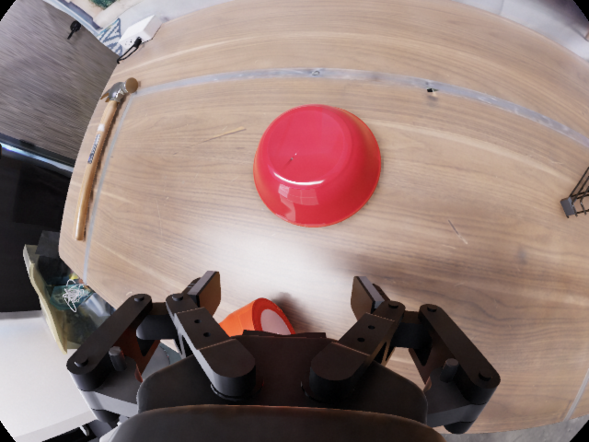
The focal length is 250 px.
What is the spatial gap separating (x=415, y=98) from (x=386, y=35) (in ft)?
0.446

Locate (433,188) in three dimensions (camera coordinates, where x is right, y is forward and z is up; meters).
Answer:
(0.165, 0.258, 0.039)

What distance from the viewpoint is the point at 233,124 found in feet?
1.124

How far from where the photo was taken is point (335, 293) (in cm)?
27.5

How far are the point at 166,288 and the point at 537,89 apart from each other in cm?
69.4

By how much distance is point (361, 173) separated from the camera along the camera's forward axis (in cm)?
24.7

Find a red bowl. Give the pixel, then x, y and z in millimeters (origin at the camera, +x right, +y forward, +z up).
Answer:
(305, 144), at (11, 247, 80)

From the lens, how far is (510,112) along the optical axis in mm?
232

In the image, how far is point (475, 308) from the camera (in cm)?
22.5

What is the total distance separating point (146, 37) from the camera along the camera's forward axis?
1.510 feet

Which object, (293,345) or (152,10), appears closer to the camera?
(293,345)

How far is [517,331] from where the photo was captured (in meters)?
0.201

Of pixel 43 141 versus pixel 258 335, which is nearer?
pixel 258 335

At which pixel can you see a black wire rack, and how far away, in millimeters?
(567, 209), 183 millimeters

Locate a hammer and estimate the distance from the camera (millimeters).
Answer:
(114, 102), 431 millimeters

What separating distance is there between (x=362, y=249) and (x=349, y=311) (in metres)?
0.075

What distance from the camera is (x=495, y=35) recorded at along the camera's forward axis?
24.1 centimetres

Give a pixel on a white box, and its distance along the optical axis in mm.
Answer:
(141, 28), 436 mm

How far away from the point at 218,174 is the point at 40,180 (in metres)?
1.716

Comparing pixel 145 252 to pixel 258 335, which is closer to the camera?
pixel 258 335

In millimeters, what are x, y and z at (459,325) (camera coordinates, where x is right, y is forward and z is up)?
(197, 228, -125)
